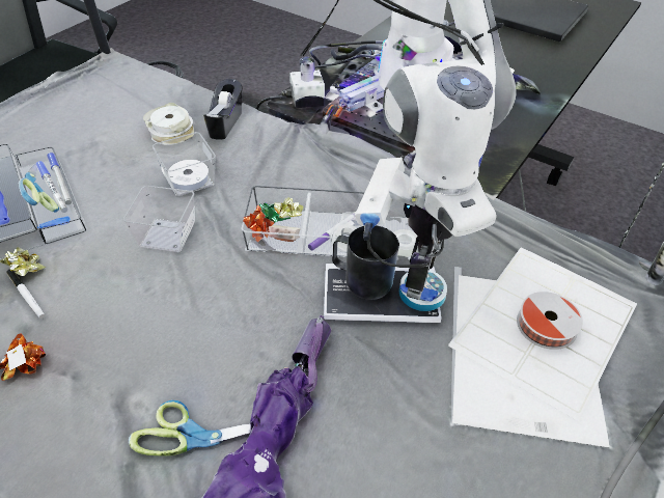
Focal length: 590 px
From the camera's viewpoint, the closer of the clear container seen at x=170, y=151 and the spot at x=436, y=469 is the spot at x=436, y=469.
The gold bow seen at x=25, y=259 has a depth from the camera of 103.8 cm.
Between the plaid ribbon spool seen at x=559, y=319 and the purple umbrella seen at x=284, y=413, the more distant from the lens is the plaid ribbon spool.
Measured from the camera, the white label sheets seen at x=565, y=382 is 90.9 cm away.
